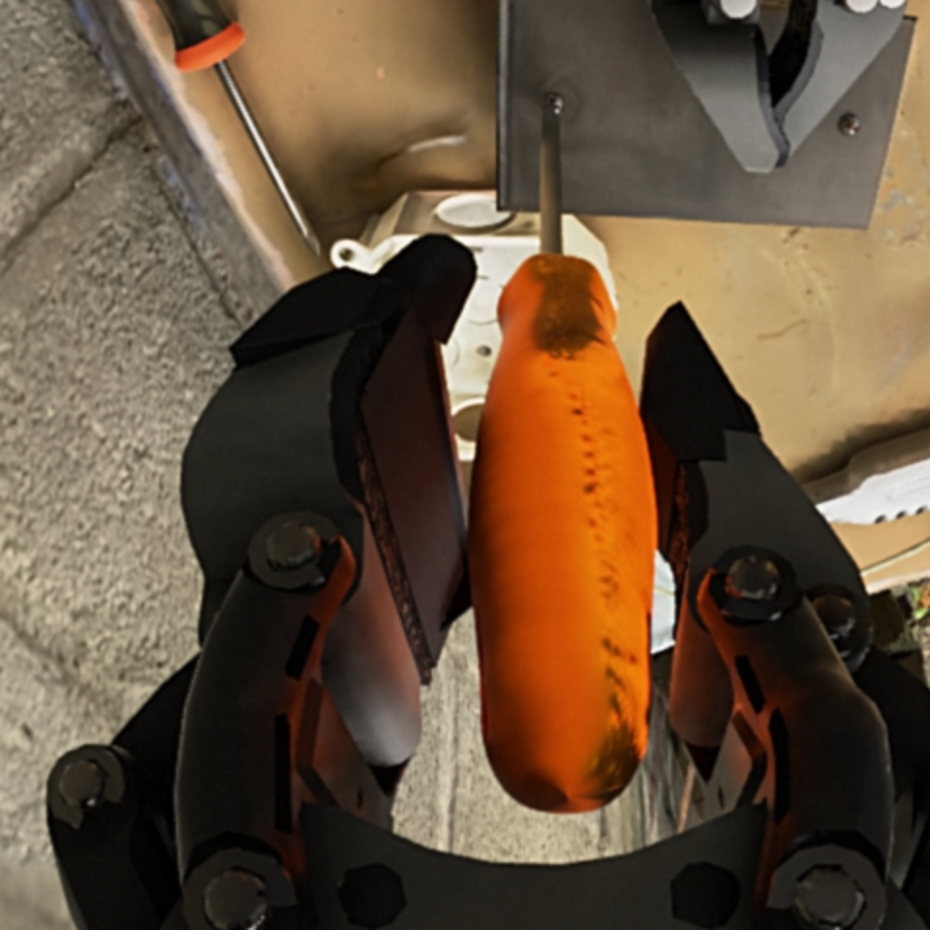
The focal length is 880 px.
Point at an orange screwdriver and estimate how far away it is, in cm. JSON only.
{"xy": [568, 471], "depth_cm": 9.6}
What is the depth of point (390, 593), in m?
0.10
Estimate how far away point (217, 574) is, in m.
0.09
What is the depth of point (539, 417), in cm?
10.4
